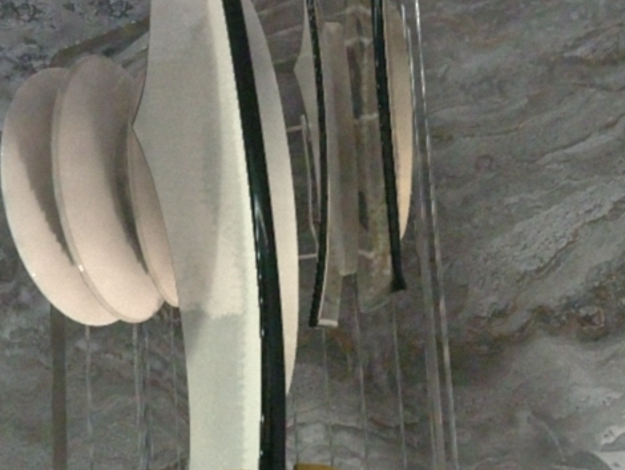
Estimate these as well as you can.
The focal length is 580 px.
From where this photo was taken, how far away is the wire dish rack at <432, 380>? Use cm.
34.2
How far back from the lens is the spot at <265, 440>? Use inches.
3.2
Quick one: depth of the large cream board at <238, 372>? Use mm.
190
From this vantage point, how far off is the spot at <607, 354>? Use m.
0.406
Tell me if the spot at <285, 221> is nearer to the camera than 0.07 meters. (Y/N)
N
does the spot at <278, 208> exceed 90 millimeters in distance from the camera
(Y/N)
Y
